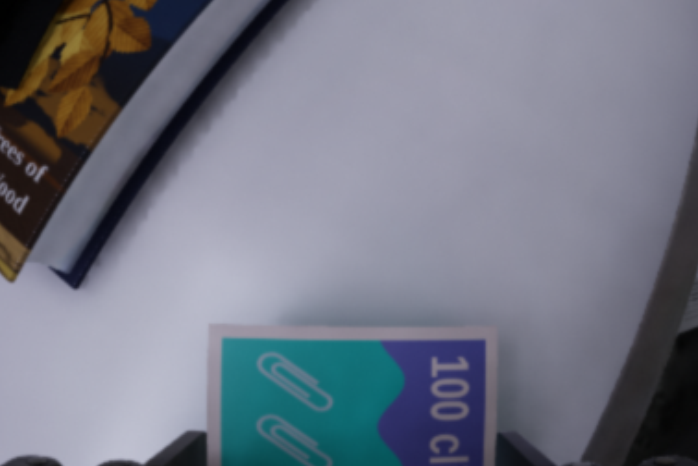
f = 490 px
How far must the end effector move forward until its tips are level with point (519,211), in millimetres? roughly 24 mm
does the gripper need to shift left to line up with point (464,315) no
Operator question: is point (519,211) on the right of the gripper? yes
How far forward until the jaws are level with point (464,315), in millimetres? roughly 21 mm
